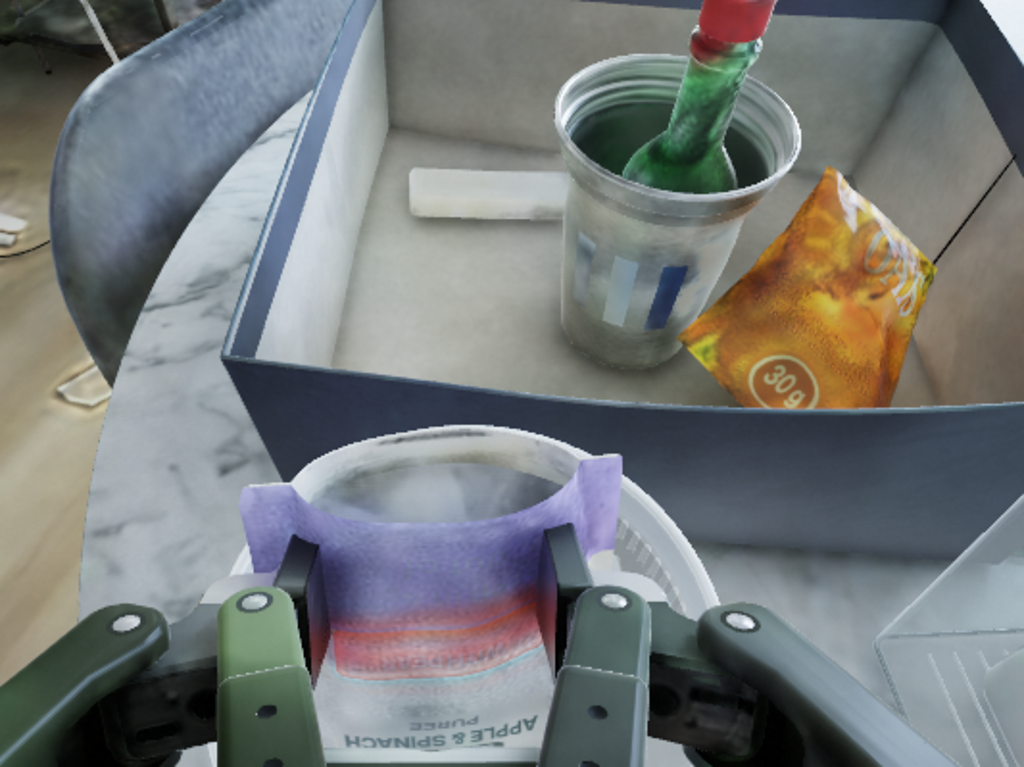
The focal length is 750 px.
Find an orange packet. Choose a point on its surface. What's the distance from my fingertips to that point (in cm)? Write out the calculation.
Where the fingertips would meet: pixel (436, 532), depth ~ 16.9 cm
Orange packet: pixel (804, 298), depth ~ 30.1 cm
Forward = object depth - fingertip depth = 30.1 - 16.9 = 13.2 cm
Right of the fingertips ~ 14.6 cm
Down from the fingertips ~ -6.7 cm
Total distance = sqrt(forward**2 + right**2 + down**2) = sqrt(13.2**2 + 14.6**2 + (-6.7)**2) = 20.8 cm
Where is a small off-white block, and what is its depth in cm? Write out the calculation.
Position in the image: (536, 187)
Edges: (487, 218), (489, 171)
Apparent span = sqrt((489 - 487)**2 + (218 - 171)**2) = 47 px
True span ~ 2.9 cm
Distance from the camera = focal length * true span / apparent span = 750 * 2.9 / 47 = 46.3 cm
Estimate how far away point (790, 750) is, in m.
0.113
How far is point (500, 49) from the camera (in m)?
0.438
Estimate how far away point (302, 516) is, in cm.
14.1
